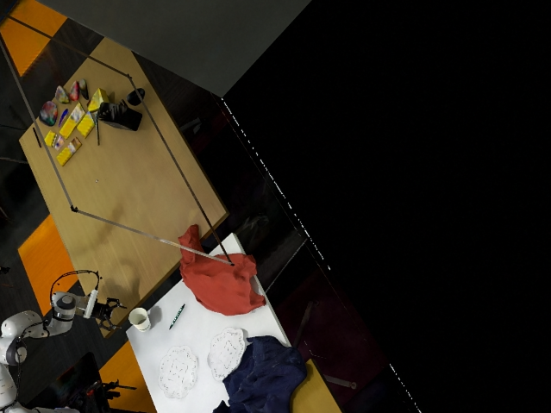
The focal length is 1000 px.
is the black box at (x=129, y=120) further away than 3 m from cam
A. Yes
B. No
A. Yes
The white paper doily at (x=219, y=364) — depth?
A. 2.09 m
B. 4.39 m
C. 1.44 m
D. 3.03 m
B. 4.39 m
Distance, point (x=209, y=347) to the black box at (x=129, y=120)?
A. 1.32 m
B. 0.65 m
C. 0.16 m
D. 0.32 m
A. 1.32 m
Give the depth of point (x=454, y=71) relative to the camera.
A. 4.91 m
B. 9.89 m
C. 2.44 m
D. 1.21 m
A. 4.91 m
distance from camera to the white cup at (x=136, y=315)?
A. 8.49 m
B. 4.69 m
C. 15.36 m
B. 4.69 m
